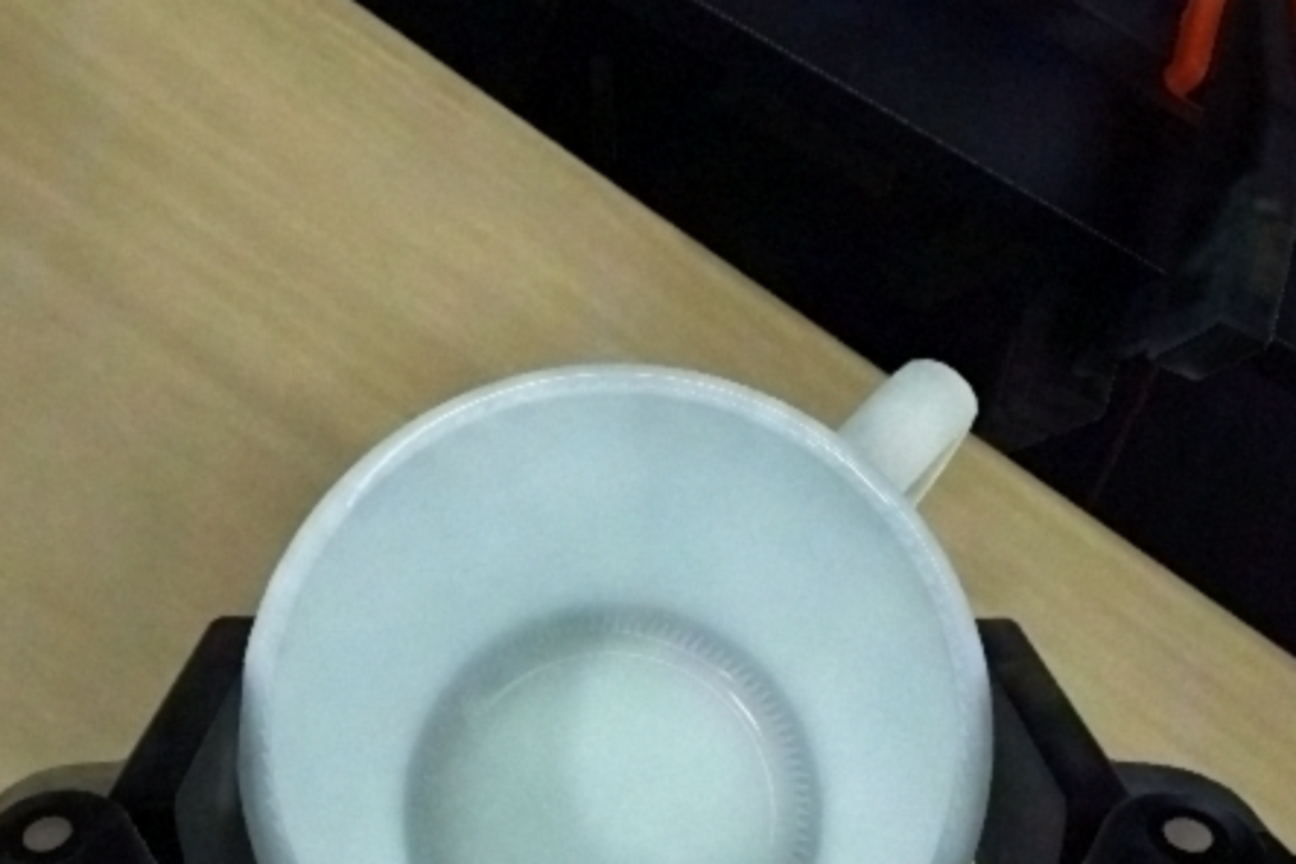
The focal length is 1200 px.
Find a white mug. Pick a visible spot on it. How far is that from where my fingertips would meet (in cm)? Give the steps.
Where the fingertips would meet: pixel (611, 642), depth ~ 15.1 cm
White mug: pixel (699, 769), depth ~ 20.6 cm
Ahead = object depth - fingertip depth = 20.6 - 15.1 = 5.5 cm
Right of the fingertips ~ 1.5 cm
Down from the fingertips ~ 2.5 cm
Distance = sqrt(ahead**2 + right**2 + down**2) = sqrt(5.5**2 + 1.5**2 + 2.5**2) = 6.2 cm
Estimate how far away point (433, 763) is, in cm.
20.5
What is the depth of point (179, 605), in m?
0.220
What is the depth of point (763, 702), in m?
0.207
